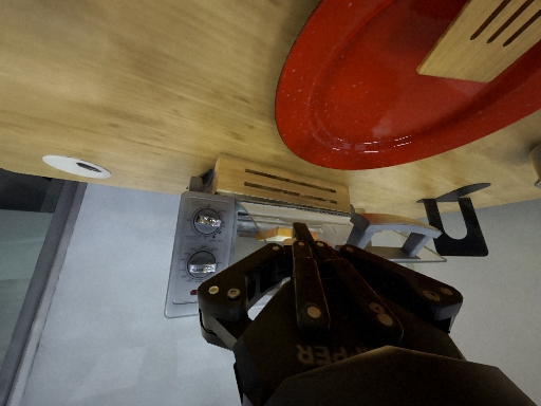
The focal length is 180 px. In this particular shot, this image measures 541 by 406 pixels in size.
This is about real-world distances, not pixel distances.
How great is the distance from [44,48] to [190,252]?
235 mm

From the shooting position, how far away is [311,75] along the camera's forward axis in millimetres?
153

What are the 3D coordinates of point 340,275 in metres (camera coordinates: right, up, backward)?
(0.034, -0.035, -0.088)

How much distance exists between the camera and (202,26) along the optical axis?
5.33 inches

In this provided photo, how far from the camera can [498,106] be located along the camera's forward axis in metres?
0.182

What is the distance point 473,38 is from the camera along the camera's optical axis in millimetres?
109

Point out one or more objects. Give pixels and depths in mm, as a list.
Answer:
- wooden spatula (454, 54): 116 mm
- black bookend (447, 244): 461 mm

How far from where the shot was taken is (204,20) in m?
0.132

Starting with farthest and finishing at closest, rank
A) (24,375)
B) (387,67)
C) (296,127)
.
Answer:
(24,375) → (296,127) → (387,67)

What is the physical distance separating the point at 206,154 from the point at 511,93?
0.361m

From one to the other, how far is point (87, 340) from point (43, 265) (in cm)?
24.0

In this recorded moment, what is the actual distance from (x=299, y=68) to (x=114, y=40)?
5.89 inches

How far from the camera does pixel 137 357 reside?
54.4 centimetres

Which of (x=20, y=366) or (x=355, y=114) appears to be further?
(x=20, y=366)

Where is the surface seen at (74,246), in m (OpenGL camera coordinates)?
(-0.585, -0.131, -0.539)

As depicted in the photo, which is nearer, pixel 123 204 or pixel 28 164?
pixel 28 164

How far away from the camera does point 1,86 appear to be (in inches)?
7.27

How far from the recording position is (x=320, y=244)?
0.123m
